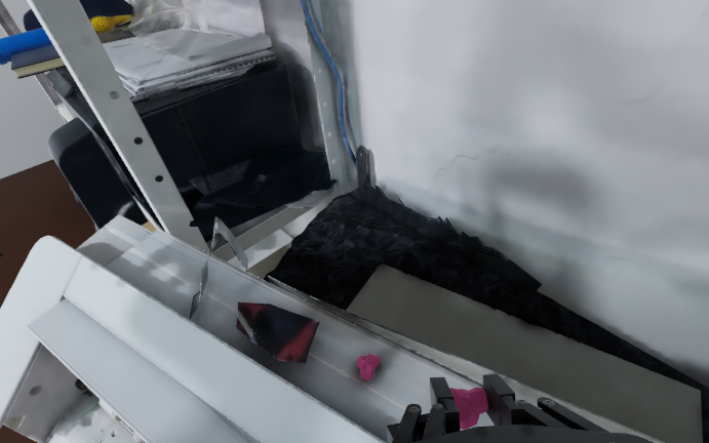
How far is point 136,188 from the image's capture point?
0.52 m

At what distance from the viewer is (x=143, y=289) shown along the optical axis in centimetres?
30.8

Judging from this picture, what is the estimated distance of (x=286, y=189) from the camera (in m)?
0.60

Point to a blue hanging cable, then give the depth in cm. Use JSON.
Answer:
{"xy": [339, 79], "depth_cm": 53.3}

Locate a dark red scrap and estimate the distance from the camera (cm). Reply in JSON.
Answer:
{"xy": [261, 329], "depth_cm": 24.8}

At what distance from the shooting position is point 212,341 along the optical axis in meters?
0.24

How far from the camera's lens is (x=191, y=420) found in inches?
8.71

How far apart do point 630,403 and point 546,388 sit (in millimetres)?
73

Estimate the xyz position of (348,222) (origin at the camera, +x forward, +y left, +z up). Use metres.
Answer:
(0.563, 0.009, -0.001)

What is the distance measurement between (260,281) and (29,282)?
0.21m

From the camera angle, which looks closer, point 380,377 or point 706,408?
point 380,377

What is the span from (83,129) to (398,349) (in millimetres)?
465

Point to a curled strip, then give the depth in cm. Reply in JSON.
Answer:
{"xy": [225, 233], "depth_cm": 27.4}

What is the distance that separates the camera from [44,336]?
0.28 metres

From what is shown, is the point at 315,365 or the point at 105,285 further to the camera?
the point at 105,285

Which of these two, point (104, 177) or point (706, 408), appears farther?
point (104, 177)

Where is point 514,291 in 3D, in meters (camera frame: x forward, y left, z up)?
(0.443, -0.196, -0.086)

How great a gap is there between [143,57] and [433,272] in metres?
0.57

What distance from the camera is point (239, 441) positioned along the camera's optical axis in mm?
209

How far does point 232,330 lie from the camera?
267 millimetres
